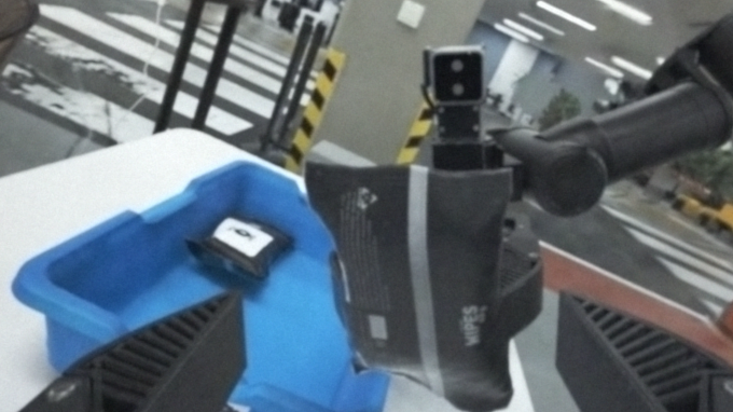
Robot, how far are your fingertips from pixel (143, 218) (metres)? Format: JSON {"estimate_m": 0.301}
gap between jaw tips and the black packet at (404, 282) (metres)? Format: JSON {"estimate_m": 0.026}
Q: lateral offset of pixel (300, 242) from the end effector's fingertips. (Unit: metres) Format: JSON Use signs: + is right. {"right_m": -0.129}
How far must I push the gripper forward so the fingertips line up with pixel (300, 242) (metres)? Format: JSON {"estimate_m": 0.380}
